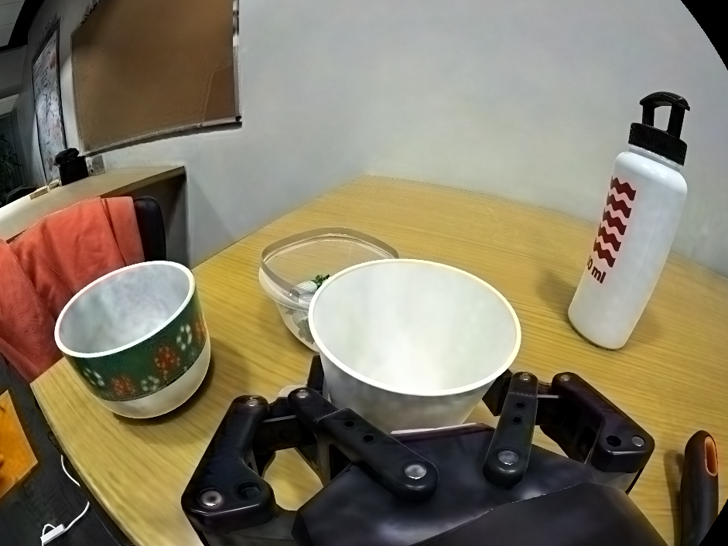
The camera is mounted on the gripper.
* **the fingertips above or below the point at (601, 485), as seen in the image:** above
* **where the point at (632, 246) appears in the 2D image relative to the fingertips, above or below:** above
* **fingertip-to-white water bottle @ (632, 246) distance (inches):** 10.4
